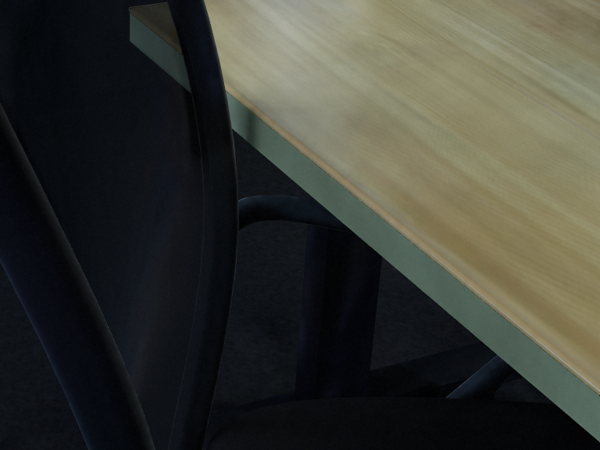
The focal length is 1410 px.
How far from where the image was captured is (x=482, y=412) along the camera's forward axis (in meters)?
1.102

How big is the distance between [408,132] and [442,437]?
254mm

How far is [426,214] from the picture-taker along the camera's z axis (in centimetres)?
85.8

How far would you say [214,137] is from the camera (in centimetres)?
97.4

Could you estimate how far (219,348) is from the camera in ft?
3.404

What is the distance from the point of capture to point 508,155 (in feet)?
3.081

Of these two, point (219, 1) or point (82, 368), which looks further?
point (219, 1)

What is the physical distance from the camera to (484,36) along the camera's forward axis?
3.713 feet

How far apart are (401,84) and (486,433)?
0.905 ft

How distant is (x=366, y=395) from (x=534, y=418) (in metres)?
0.682

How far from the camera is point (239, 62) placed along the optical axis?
105.3 cm

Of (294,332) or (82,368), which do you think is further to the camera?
(294,332)

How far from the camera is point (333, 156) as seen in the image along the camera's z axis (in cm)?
92.1

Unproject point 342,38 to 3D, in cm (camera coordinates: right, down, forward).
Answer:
(3.4, -14.7, 110.8)

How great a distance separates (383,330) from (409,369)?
0.833ft

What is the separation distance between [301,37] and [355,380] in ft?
2.404

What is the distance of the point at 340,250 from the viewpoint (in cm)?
163.8

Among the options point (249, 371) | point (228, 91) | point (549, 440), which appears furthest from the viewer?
point (249, 371)

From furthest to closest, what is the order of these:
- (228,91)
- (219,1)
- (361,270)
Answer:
1. (361,270)
2. (219,1)
3. (228,91)

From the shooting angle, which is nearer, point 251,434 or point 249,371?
point 251,434

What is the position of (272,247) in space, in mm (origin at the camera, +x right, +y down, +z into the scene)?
(-45, 36, 2294)

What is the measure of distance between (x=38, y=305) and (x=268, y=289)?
1.628m

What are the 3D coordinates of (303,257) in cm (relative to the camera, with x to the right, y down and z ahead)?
(0.6, 5.2, 227.1)
